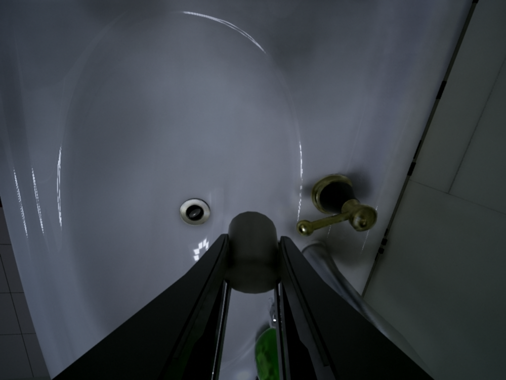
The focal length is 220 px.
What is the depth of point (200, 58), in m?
0.281
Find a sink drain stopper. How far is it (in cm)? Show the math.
Position in the image: (195, 212)
Opposite edges: (179, 211), (210, 211)
Size in pixels = 210 - 179 = 31 px
True size ≈ 6.3 cm
Distance = focal length × true size / size in pixels = 220 × 6.3 / 31 = 44.7 cm
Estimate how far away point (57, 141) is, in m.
0.255
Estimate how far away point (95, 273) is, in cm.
34.9
